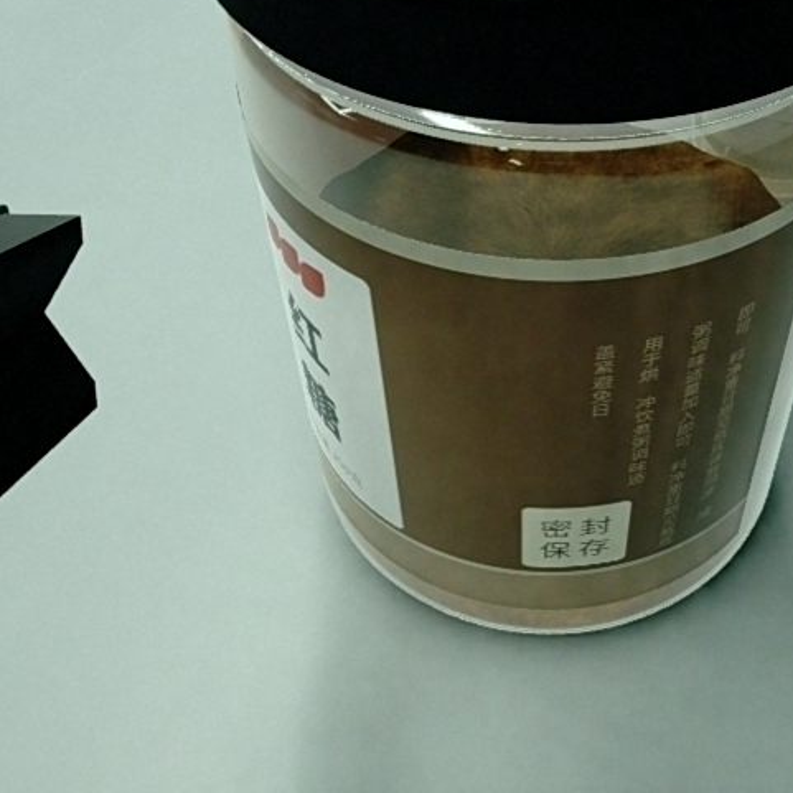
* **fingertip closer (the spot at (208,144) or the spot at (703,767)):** spot at (703,767)
